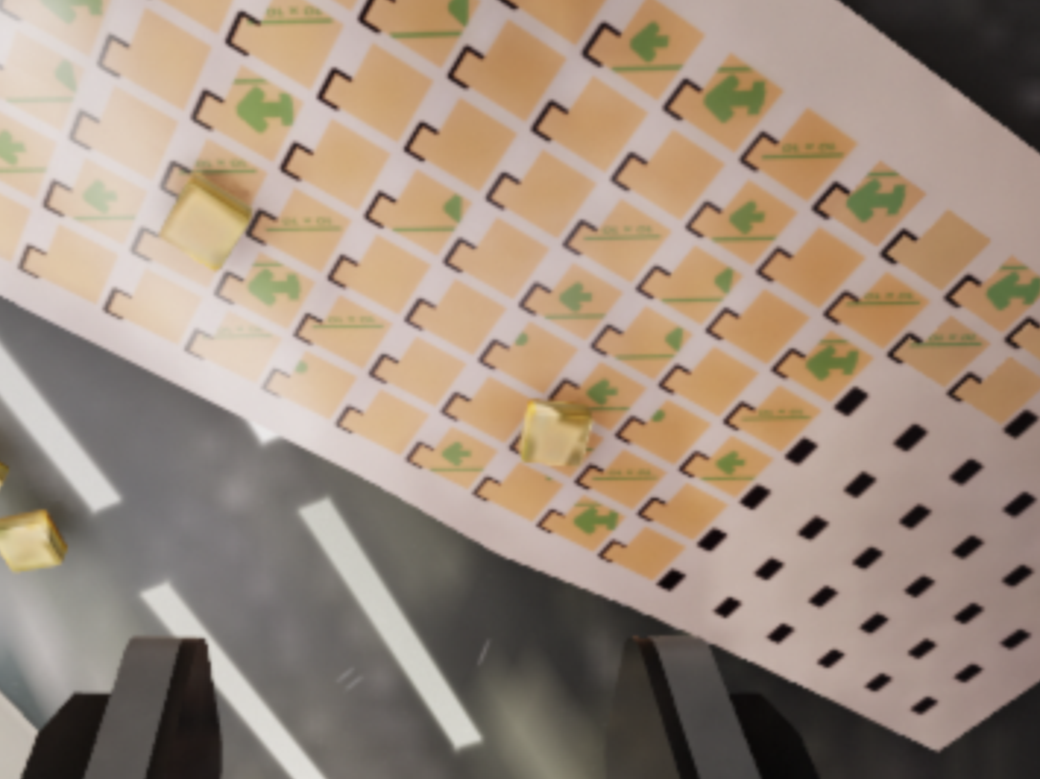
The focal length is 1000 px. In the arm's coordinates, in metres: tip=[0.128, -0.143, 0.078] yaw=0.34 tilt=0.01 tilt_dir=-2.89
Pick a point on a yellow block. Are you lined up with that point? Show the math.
Yellow block: pixel (543, 443)
Spot straight below the gripper: (408, 339)
Gap right in the picture ≈ 0.024 m
Gap up in the picture ≈ -0.017 m
Picture right, in the arm's axes = (cos(yaw), sin(yaw)) = (cos(0.34), sin(0.34)) = (0.943, 0.333)
Picture up, in the arm's axes = (-sin(yaw), cos(yaw)) = (-0.333, 0.943)
Move = gap right * picture right + gap up * picture up = 0.024 * (0.943, 0.333) + (-0.017) * (-0.333, 0.943) = (0.028, -0.008) m
Goal = tip + move = (0.128, -0.143) + (0.028, -0.008) = (0.156, -0.151) m
Distance to move = sqrt(0.028^2 + (-0.008)^2) = 0.029 m
Lined up (within 0.02 m)? 0.029 >= 0.02, so no
